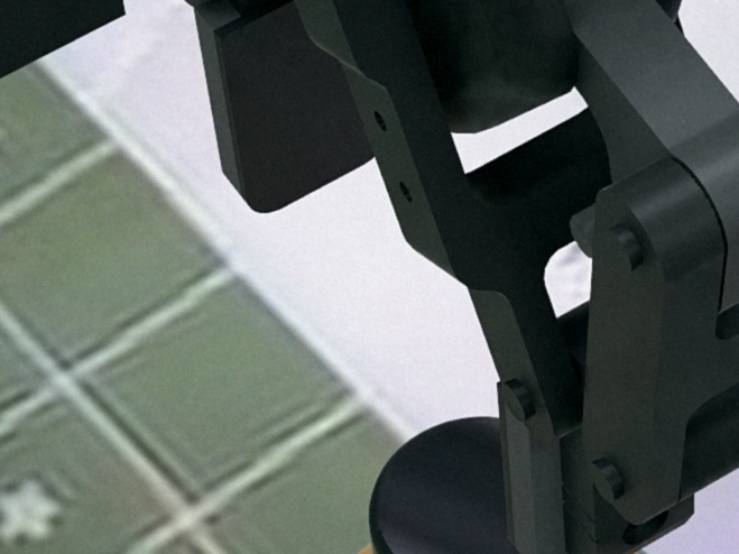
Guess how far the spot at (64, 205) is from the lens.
91.2 cm.
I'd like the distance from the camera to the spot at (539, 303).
42.5 cm.
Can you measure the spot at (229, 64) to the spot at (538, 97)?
9.6 cm.
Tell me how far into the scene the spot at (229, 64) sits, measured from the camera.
48.4 cm.
